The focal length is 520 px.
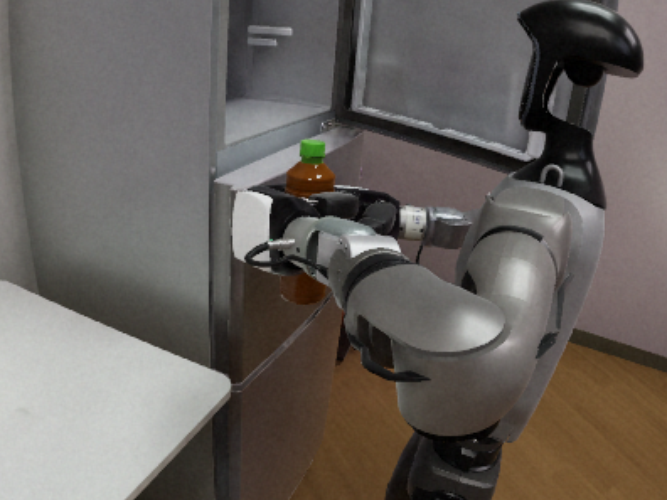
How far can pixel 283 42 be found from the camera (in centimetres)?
112.4

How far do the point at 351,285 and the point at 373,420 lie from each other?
1.544m

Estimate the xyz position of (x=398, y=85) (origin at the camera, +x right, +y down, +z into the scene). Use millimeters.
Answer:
(136, -336, 1028)

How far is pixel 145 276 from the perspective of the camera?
876mm

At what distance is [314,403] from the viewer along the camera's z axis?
51.69 inches

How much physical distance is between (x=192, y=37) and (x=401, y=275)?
531 millimetres

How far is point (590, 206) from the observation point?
451mm

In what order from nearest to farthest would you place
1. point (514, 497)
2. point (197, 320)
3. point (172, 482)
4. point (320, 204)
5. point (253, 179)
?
1. point (320, 204)
2. point (253, 179)
3. point (197, 320)
4. point (172, 482)
5. point (514, 497)

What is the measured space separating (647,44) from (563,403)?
1.542 meters

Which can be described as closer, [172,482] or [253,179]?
[253,179]

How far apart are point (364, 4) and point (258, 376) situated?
0.764m

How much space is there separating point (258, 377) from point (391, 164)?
5.636 feet

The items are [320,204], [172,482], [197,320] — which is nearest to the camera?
[320,204]

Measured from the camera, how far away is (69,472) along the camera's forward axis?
548 millimetres

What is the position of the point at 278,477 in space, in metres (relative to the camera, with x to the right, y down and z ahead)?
(-0.127, 0.559, 1.199)

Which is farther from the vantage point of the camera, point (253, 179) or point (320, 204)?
point (253, 179)

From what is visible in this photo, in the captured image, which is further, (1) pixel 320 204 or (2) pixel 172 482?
(2) pixel 172 482

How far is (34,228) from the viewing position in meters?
0.958

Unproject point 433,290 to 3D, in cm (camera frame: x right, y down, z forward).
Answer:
(5.6, 2.2, 29.0)

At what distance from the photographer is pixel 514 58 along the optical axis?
0.856m

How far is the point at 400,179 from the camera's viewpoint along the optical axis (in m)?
2.480

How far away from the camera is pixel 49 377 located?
0.698 metres

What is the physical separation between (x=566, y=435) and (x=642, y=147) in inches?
49.18
